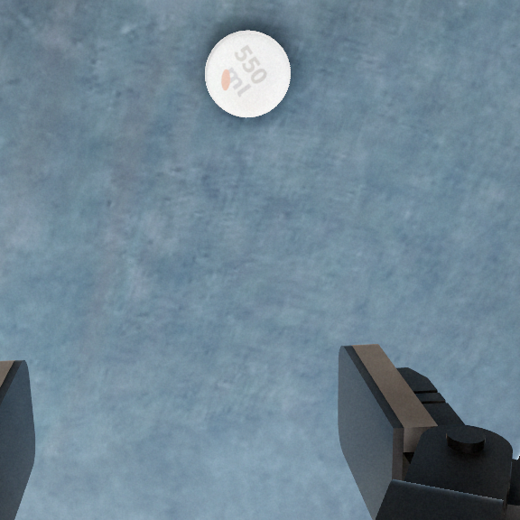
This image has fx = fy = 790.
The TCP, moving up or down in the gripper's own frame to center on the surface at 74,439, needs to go 10.3 cm down.
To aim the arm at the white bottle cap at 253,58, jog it 2.8 cm to the right and 6.2 cm up.
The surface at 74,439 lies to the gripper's left.
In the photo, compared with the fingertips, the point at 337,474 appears lower.
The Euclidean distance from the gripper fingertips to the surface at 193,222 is 17.8 cm.
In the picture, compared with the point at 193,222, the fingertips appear lower.
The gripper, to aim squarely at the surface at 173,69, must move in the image up.
